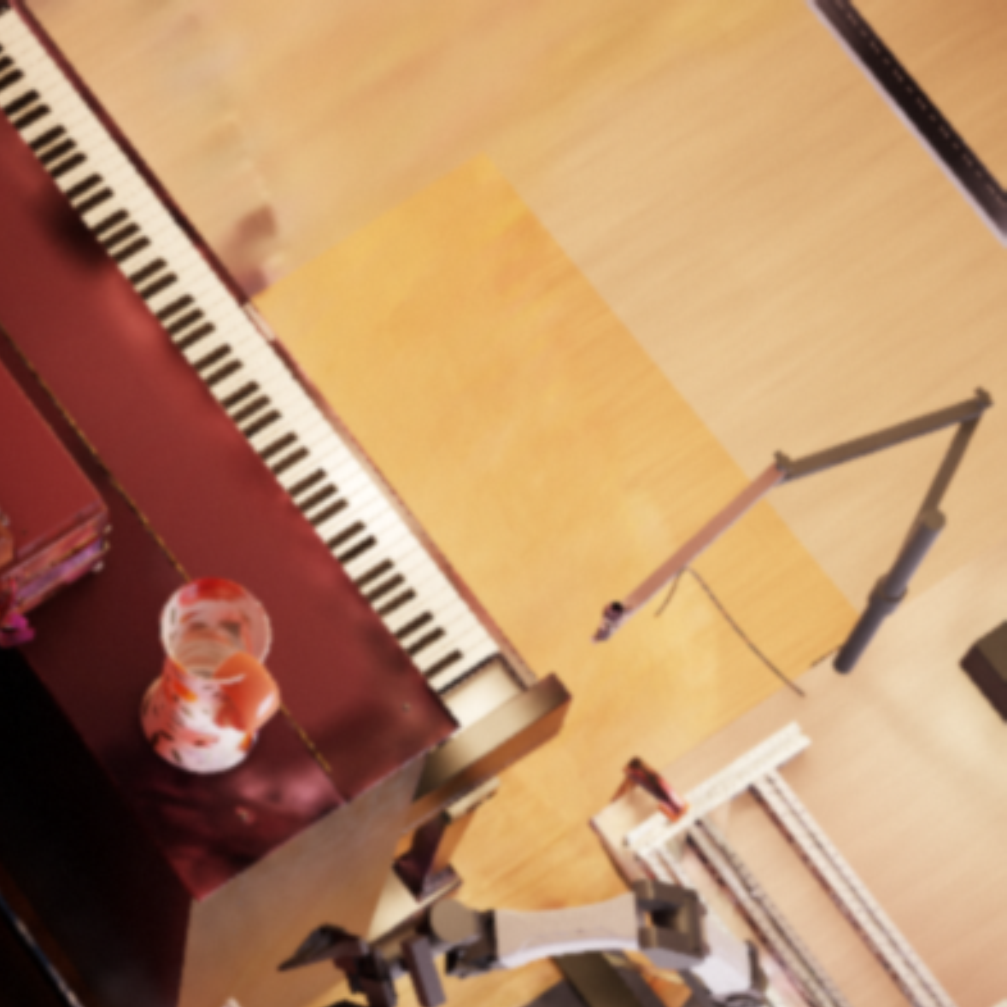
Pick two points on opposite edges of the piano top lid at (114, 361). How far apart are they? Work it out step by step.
Real size ~ 17.1 cm
Edge pixels: (59, 403), (163, 326)
Apparent size = sqrt((163 - 59)**2 + (403 - 326)**2) = 129 px
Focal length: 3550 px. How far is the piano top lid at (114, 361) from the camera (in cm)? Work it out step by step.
Depth = focal length * real size / apparent size = 3550 * 17.1 / 129 = 470.6 cm
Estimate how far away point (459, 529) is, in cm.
584.7
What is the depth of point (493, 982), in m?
5.586
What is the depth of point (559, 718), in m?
4.965
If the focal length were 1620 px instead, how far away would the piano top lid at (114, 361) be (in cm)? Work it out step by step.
Depth = focal length * real size / apparent size = 1620 * 17.1 / 129 = 214.7 cm
